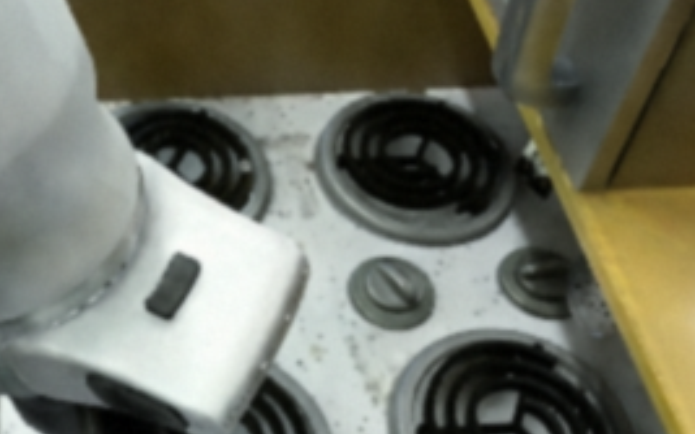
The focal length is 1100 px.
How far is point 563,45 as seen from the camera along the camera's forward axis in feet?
1.376

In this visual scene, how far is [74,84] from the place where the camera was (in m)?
0.274

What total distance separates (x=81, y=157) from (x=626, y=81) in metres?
0.186

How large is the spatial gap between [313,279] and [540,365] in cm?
14.0

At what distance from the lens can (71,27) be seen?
0.277 metres

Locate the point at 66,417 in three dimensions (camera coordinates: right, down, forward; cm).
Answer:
(-9.5, 6.8, 36.6)

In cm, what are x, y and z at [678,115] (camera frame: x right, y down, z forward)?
(11.1, -3.5, 39.6)

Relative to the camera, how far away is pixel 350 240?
0.708 m

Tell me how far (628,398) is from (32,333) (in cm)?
43.8

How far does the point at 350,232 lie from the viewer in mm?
712

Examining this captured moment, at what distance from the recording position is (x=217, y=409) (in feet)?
1.011

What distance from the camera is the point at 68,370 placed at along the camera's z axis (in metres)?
0.314

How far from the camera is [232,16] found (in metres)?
0.721

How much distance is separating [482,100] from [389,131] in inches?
3.73
